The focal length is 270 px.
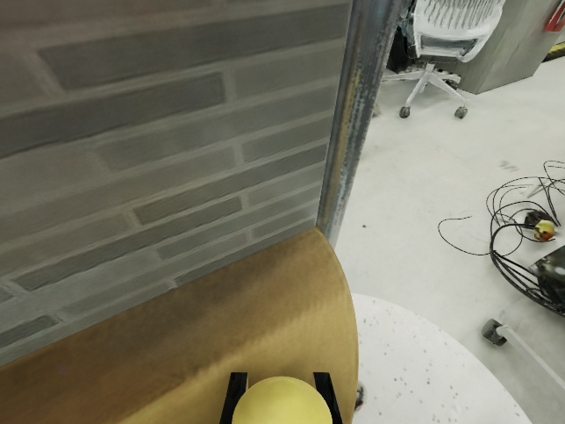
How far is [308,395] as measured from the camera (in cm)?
9.3

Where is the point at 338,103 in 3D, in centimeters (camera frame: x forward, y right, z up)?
(13.9, 2.9, 5.6)

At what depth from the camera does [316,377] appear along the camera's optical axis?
0.117m

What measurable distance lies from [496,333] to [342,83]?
109.5 cm

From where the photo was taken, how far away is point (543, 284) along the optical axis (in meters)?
0.996

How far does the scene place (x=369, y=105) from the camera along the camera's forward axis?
0.138 meters

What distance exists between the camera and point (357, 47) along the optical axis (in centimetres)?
11.7

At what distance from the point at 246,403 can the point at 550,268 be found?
139.4 cm

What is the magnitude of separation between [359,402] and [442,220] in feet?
4.191

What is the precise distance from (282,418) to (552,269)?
1.391 metres

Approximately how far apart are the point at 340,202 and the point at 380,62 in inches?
3.62

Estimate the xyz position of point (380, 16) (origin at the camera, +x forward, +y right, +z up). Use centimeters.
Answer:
(10.7, 3.9, 7.8)

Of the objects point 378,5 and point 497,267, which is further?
point 497,267

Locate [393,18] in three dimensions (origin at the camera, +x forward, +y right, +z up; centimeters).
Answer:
(11.0, 4.5, 7.9)

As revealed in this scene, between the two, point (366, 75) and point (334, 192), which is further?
point (334, 192)

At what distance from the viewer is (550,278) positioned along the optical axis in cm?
101.2

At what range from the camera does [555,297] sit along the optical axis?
962mm

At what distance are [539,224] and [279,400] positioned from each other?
1.566m

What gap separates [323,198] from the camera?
0.632 feet

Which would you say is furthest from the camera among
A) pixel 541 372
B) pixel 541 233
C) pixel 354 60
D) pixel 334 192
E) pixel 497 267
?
pixel 541 233

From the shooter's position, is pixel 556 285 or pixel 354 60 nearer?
pixel 354 60

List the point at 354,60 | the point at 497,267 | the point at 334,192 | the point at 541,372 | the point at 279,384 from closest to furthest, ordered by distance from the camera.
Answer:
the point at 279,384, the point at 354,60, the point at 334,192, the point at 541,372, the point at 497,267

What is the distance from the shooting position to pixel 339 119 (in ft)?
0.474
